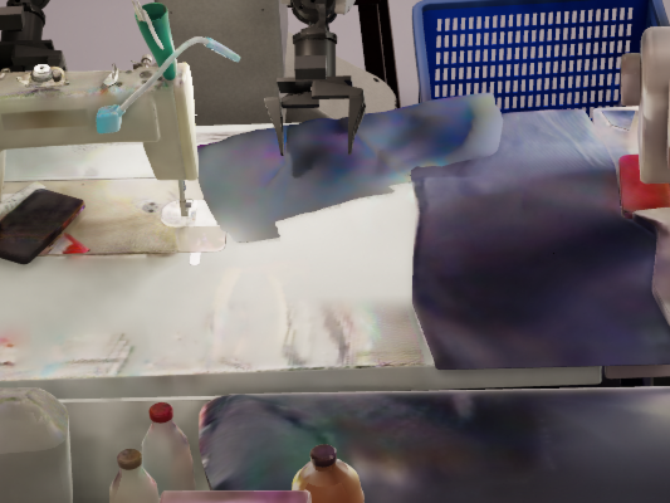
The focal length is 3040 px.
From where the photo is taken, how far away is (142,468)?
372.9 centimetres

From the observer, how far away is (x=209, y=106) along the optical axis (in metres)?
4.61

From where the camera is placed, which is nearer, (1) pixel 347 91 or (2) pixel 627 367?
(2) pixel 627 367

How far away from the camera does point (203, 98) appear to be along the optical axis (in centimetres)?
460.0

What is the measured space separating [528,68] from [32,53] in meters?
0.98

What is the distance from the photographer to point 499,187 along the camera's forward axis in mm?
4143

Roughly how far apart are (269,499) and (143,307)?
70.6cm

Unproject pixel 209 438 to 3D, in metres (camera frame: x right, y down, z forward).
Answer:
(-0.155, 0.231, 3.763)

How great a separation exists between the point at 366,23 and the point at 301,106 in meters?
0.99

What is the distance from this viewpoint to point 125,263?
4066 mm

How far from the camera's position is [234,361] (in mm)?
3881

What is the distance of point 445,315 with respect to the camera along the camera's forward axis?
12.866 feet

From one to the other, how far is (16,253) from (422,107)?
0.63 metres

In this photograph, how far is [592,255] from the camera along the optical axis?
4006 mm

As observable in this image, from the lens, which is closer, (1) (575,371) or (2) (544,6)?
(1) (575,371)

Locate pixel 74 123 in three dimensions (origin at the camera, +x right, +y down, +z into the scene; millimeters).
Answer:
(-344, -169, 4020)

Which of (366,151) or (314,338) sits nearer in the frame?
(314,338)
